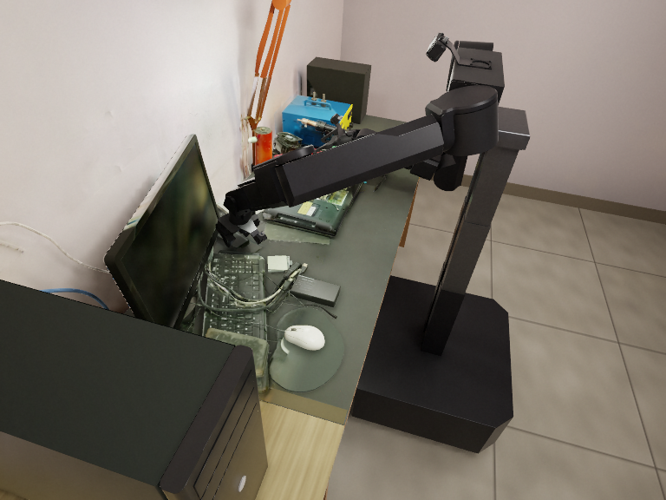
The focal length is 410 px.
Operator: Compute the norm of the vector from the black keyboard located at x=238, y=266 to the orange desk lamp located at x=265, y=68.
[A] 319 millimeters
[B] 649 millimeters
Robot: B
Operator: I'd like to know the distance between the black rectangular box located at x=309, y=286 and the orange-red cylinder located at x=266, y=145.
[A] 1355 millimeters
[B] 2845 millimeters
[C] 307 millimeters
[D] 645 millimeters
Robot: D
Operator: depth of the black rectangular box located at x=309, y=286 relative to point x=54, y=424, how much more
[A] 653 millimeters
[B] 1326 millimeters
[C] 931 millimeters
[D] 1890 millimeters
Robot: A
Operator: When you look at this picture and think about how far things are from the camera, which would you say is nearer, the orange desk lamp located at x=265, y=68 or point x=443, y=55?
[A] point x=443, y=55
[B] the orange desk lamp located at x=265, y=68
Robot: B
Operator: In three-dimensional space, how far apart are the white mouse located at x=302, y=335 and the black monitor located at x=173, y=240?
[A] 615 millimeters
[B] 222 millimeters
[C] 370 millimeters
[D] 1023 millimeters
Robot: C
